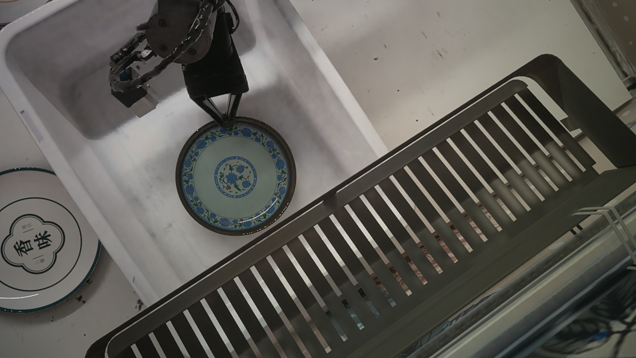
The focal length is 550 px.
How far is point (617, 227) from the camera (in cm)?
36.4
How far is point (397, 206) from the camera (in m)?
0.43
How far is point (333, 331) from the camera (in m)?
0.40
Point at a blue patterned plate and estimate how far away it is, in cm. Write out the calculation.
Location: (257, 180)
Edges: (176, 188), (295, 165)
Apparent size = sqrt((295 - 176)**2 + (188 - 165)**2) = 121 px
Real size ~ 15.2 cm
Distance = focal length * real size / apparent size = 550 * 15.2 / 121 = 69.1 cm
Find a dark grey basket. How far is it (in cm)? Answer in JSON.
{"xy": [416, 308], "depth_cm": 39.8}
